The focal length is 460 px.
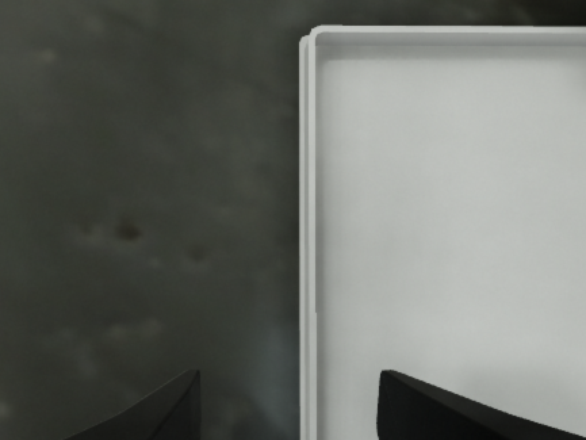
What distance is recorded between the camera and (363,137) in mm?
122

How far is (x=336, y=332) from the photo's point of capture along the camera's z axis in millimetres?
118

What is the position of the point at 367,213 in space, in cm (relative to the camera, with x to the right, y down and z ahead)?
(1.9, -0.2, 12.1)

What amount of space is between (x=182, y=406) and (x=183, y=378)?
1.4 centimetres

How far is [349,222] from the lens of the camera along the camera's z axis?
0.120m

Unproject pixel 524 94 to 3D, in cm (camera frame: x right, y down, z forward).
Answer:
(6.0, -3.3, 12.7)

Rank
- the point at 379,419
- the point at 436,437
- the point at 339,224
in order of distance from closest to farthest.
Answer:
the point at 436,437, the point at 379,419, the point at 339,224

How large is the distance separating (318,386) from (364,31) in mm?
89

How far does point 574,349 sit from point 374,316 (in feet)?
0.170

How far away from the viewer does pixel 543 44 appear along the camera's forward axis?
0.415ft

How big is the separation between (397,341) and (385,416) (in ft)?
0.099

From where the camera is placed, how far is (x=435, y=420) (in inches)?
2.75

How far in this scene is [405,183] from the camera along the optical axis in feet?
0.401

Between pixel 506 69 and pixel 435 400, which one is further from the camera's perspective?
pixel 506 69

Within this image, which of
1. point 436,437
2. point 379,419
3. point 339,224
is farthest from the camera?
point 339,224

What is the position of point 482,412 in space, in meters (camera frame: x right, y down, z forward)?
(0.025, 0.026, 0.064)

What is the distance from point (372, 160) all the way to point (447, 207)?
2.3 cm

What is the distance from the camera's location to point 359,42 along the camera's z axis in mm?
121

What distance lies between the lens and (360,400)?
118mm

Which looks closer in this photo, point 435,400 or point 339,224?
point 435,400

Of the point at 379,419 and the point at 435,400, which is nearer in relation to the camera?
the point at 435,400

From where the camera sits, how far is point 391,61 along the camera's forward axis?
0.123 m
